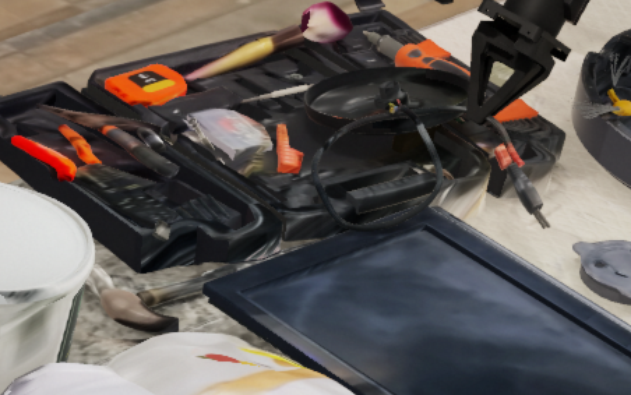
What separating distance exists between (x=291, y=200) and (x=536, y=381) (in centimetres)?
36.3

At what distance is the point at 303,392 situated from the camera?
3.218 meters

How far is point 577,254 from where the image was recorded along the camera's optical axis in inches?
144.56

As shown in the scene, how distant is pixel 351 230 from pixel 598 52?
0.587 metres

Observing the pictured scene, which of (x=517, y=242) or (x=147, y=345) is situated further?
(x=517, y=242)

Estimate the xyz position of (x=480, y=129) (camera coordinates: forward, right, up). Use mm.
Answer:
(3777, 156, 65)

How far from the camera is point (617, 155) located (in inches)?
148.72

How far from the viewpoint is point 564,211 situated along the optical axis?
3.737 metres

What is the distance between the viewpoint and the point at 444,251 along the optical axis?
11.595 ft

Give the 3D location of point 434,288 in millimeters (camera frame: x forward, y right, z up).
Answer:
(3476, 104, -79)

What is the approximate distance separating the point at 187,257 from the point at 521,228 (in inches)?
13.46

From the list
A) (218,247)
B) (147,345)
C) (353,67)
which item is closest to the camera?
(147,345)

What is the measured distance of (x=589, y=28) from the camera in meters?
4.069

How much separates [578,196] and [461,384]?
46.9 cm

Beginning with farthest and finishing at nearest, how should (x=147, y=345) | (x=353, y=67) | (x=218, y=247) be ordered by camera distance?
(x=353, y=67), (x=218, y=247), (x=147, y=345)

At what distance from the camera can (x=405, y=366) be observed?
132.08 inches

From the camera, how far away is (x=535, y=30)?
3.572m

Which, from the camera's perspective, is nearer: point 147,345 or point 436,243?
point 147,345

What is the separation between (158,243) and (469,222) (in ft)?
1.083

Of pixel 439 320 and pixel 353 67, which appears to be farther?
pixel 353 67

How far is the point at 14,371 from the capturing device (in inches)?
129.02

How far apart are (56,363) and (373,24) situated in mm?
821

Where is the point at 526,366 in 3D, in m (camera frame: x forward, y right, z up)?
(3.386, 0.179, -0.143)
